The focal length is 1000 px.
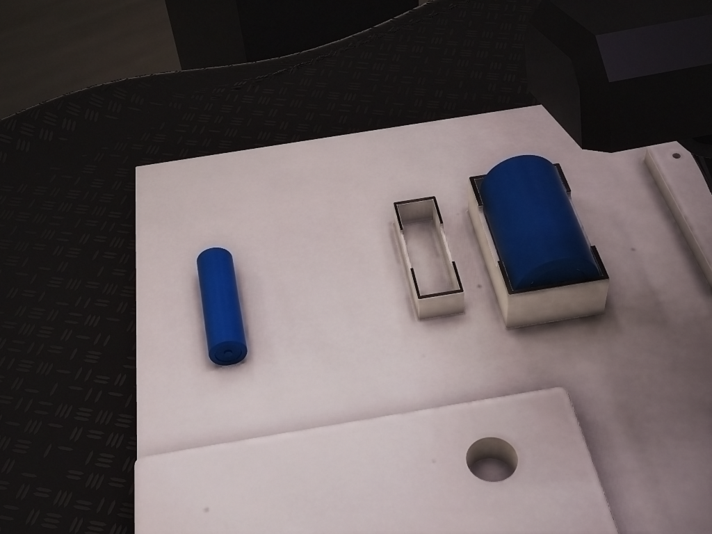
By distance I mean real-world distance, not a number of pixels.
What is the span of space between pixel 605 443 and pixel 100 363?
0.638ft

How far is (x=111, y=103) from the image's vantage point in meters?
0.502

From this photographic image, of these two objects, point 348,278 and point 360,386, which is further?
point 348,278

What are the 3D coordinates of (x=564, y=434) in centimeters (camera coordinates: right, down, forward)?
(7.0, 5.6, 33.6)

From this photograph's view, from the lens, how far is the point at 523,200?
1.264ft

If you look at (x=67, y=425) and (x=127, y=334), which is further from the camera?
(x=127, y=334)

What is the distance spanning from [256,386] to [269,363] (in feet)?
0.038

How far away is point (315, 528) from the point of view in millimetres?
320

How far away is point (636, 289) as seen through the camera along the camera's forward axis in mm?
394

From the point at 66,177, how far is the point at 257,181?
0.094m

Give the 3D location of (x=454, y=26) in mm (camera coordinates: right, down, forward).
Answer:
(52, -127, 531)

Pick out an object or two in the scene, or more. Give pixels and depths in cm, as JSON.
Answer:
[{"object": "thin blue cylinder", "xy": [217, 329], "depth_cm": 37.6}, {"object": "large blue cylinder", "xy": [527, 251], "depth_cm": 37.1}]

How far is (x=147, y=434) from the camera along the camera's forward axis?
364 millimetres

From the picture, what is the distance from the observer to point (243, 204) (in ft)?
1.449

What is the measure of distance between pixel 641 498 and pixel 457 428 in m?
0.065

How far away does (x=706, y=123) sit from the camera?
0.247m

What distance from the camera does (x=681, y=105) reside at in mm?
244

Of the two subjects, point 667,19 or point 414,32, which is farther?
point 414,32
